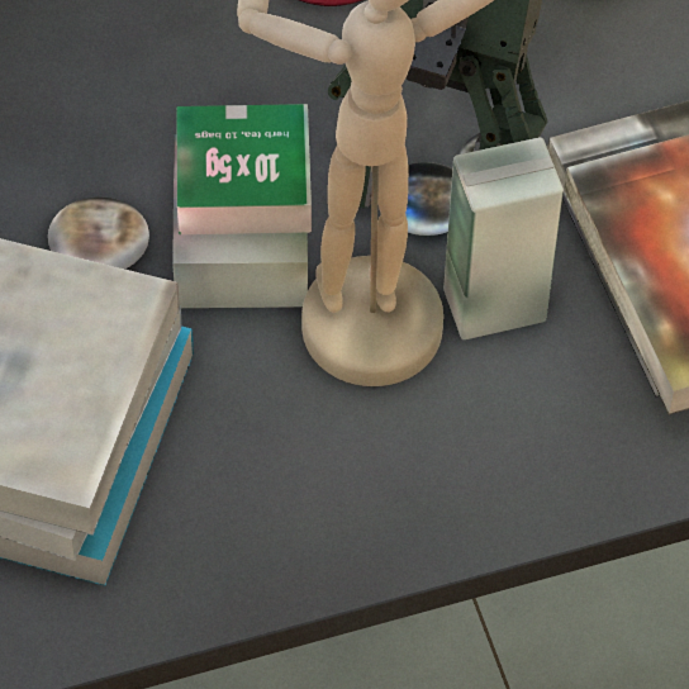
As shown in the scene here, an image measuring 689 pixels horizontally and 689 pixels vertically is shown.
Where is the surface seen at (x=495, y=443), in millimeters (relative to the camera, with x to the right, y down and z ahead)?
(87, 57, 1667)

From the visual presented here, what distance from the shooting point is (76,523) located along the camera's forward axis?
1.565 meters

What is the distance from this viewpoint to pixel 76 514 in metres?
1.557

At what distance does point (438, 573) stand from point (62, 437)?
0.740 ft

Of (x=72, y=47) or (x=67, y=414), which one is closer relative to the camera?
(x=67, y=414)

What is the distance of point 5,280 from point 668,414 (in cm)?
38.9

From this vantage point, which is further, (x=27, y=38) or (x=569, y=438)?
(x=27, y=38)

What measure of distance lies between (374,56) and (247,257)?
0.237m

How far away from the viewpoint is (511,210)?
1605mm

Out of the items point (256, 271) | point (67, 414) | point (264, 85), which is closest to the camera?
point (67, 414)

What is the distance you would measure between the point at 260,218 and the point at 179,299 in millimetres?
74

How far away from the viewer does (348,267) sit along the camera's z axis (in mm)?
1711

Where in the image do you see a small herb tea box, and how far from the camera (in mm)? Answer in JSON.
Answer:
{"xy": [228, 162], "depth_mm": 1682}

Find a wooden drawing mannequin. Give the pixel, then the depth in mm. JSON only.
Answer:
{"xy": [356, 313], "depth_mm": 1693}

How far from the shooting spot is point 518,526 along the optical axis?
163.8cm

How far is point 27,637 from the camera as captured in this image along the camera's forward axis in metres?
1.595

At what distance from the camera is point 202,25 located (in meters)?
1.834

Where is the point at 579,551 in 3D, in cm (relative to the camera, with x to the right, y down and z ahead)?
(13.3, 11.7, 163.1)

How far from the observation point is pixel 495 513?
5.388 feet
